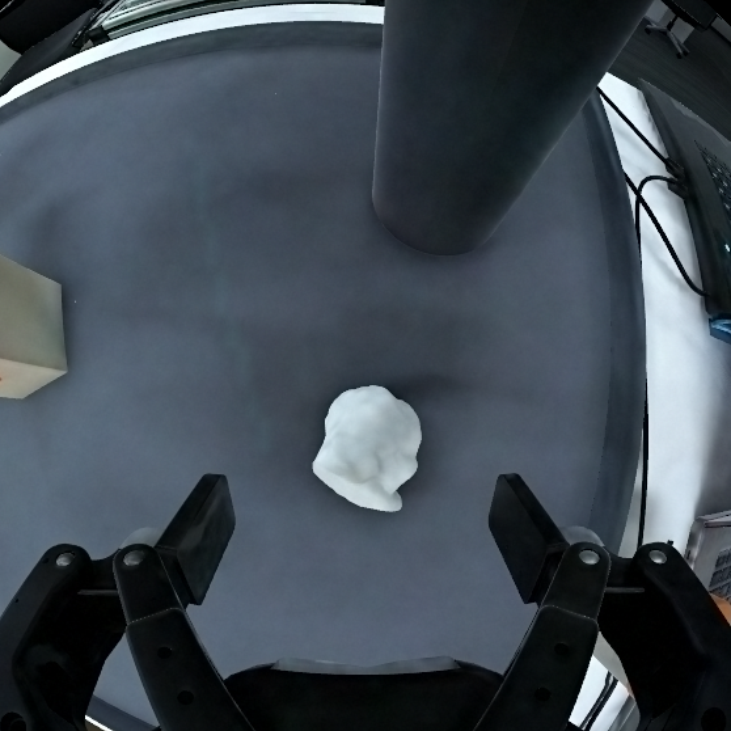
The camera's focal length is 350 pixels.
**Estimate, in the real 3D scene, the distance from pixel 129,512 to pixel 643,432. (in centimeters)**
32.5 cm.

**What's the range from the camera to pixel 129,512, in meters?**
0.165 m.

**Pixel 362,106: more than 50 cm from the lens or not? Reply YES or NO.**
NO.

